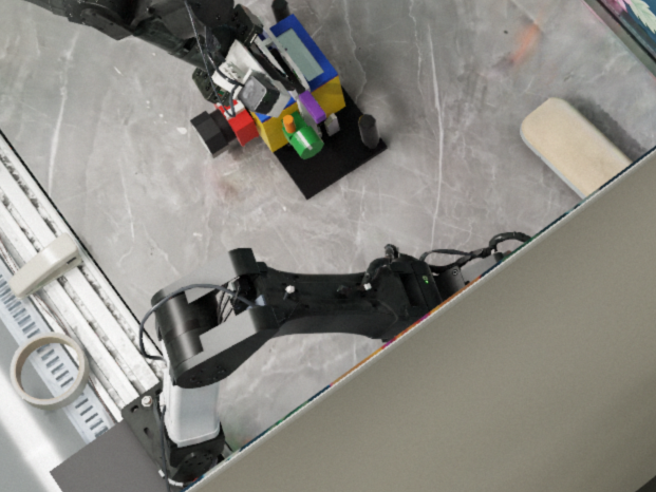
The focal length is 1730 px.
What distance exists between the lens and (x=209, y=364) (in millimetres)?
1675

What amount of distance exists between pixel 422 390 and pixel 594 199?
188 mm

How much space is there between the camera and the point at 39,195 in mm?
2213

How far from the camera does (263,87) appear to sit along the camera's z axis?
1.840 m

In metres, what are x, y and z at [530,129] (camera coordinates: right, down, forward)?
(0.249, -0.143, 2.122)

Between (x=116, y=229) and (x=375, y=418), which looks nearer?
(x=375, y=418)

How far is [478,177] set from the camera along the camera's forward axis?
2154 millimetres

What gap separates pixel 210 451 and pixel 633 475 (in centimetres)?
48.3

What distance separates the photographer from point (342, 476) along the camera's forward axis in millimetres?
1245

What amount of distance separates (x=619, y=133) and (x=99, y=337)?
0.695 meters

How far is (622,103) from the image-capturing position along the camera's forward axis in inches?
85.37

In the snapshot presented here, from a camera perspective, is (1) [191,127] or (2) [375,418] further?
(1) [191,127]

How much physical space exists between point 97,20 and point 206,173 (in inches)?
16.04

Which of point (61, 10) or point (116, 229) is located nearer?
point (61, 10)

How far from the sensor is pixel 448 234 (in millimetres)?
2131

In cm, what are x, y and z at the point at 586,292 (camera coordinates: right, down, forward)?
(19.0, 3.4, 126.5)

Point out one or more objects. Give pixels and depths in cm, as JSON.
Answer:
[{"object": "beige glasses case", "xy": [549, 130], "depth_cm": 211.5}, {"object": "pale stapler", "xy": [43, 266], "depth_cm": 213.0}, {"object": "black faceted cylinder", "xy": [213, 135], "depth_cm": 211.3}]

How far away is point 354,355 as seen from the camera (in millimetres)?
2087
